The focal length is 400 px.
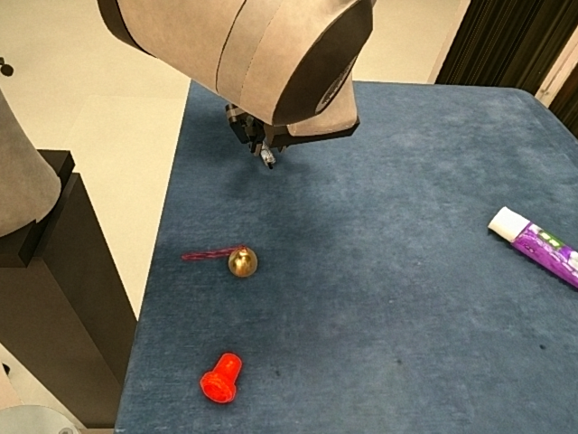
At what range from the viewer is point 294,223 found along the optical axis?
1.629 feet

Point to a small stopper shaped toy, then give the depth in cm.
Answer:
(224, 384), 33.1 cm

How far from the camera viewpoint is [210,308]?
0.407 meters

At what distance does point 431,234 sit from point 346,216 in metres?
0.107

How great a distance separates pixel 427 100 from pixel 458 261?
0.356 m

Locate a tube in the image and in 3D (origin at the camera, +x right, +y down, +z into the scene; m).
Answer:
[550,256], at (0.299, 0.045, 0.473)

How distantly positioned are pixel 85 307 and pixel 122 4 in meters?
0.445

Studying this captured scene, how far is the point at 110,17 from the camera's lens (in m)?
0.259

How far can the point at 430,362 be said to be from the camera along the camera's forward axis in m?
0.394

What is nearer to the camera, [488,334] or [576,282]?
[488,334]

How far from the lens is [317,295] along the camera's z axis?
1.415 feet

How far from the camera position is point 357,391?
1.208ft

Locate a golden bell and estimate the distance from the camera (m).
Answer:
(239, 264), 0.427 m

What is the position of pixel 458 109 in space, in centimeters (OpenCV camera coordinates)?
(29.4, -18.6, 71.0)

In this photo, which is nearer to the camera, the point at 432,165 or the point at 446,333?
the point at 446,333

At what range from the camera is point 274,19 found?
0.233 meters

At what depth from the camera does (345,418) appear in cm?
35.1

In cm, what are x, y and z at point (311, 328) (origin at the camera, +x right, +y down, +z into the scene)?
(2.2, 11.3, 40.4)

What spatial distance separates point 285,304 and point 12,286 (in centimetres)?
33.7
